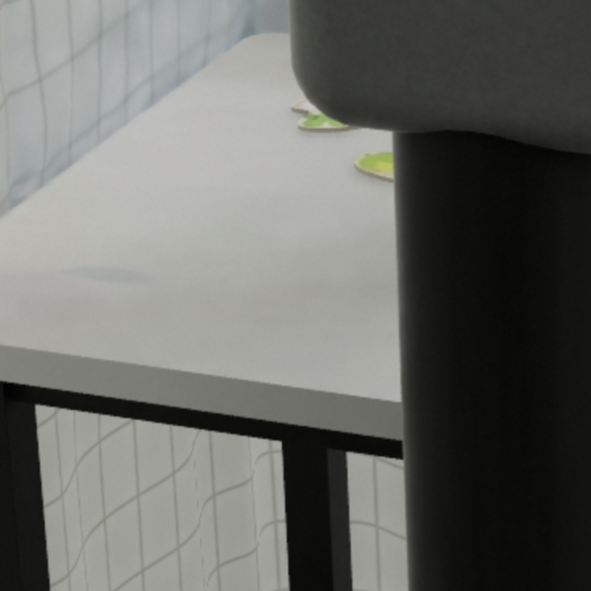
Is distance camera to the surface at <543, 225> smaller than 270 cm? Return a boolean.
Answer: True
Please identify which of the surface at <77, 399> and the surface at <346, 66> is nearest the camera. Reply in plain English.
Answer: Of the surface at <77, 399> and the surface at <346, 66>, the shallower in depth is the surface at <346, 66>.
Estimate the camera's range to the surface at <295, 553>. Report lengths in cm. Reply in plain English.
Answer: The estimated depth of the surface at <295, 553> from the camera is 271 cm.
